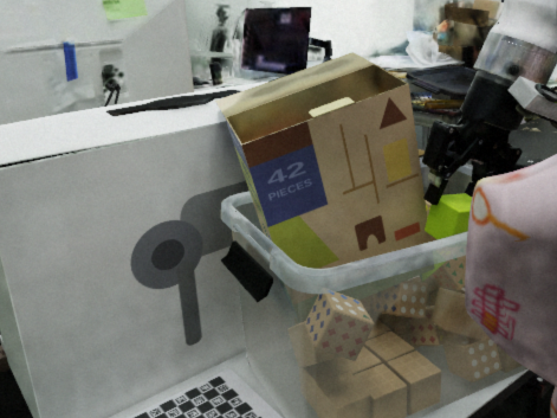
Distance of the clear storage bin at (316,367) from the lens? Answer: Judging by eye, the clear storage bin at (316,367) is 658 millimetres from the camera.
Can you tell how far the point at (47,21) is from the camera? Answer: The distance between the lens and the point at (47,21) is 1145 millimetres.
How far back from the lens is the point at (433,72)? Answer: In this image, the depth of the point at (433,72) is roughly 2029 millimetres.
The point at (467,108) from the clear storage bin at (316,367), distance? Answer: The point at (467,108) and the clear storage bin at (316,367) sit about 368 millimetres from each other.
